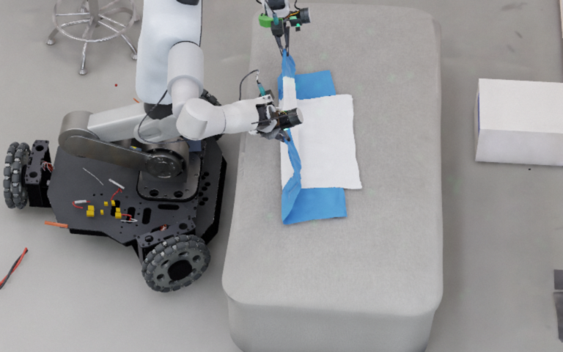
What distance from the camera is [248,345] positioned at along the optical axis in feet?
13.040

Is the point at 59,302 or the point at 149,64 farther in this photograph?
the point at 59,302

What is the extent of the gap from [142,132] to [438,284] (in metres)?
0.925

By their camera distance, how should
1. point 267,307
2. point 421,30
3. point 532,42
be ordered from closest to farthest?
point 267,307 < point 421,30 < point 532,42

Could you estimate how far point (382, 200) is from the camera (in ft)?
13.007

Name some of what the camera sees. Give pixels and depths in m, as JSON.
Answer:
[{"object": "stool", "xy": [83, 9], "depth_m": 4.948}]

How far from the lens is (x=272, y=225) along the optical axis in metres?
3.922

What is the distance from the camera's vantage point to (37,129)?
15.138 feet

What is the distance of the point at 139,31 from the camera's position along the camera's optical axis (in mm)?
4899

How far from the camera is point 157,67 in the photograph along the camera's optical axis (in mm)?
3841

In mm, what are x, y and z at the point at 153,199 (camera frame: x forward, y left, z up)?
(4266, 360, -67)

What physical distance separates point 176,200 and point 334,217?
55.2 centimetres

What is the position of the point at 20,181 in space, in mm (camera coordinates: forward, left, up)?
(4334, 745, -16)

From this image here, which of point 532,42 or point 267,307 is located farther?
point 532,42

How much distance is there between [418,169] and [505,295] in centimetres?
46.0

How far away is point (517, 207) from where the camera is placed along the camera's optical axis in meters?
4.418

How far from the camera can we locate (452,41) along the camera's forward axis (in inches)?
191.99

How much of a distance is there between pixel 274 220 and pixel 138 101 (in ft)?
3.074
